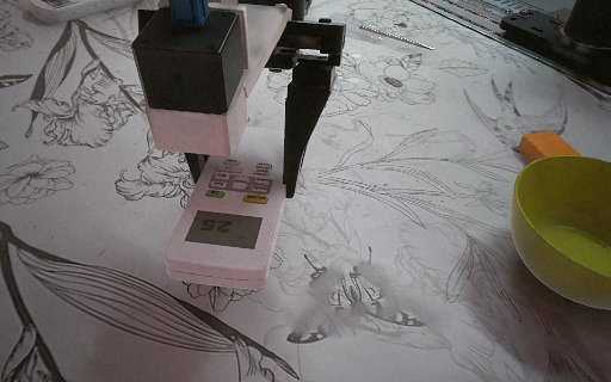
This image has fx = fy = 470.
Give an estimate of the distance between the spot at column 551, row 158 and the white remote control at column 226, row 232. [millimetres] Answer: 230
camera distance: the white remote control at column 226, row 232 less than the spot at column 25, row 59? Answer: Yes
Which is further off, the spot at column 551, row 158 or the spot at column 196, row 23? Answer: spot at column 551, row 158
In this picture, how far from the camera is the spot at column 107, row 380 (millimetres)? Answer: 245
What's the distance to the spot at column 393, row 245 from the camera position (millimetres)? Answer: 325
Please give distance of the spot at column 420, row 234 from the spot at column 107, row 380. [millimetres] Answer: 216
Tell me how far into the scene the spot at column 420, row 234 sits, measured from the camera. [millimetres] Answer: 334
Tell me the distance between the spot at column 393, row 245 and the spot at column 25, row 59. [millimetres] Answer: 425
